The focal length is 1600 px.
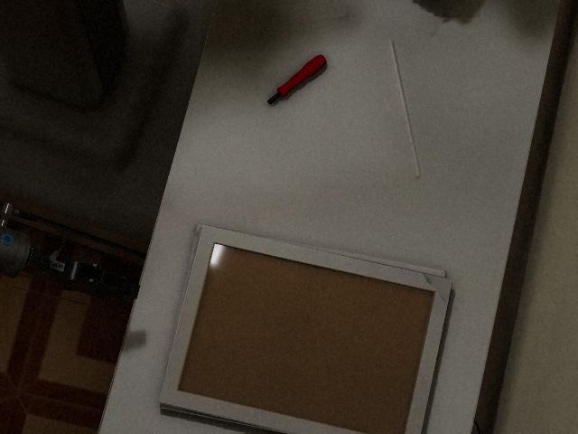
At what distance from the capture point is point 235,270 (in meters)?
2.076

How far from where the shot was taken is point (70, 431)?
2818 mm

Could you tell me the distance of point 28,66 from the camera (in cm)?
251.6

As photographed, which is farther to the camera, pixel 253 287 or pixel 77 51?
pixel 77 51

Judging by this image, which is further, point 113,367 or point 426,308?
point 113,367

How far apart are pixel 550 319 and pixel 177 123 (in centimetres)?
102.7

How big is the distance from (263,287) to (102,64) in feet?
2.092

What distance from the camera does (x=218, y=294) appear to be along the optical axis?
6.782ft

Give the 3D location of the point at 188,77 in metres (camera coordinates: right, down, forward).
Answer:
(-0.169, -0.235, 2.681)

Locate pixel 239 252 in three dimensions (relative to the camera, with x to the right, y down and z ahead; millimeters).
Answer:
(-64, 47, 2083)

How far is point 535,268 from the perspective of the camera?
2080 millimetres

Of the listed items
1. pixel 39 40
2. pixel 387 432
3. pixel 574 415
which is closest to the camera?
pixel 574 415

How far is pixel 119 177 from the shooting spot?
2631mm

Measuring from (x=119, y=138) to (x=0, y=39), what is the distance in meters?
0.278

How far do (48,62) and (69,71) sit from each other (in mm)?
36

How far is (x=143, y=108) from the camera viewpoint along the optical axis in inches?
104.01

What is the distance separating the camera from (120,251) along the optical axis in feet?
9.043
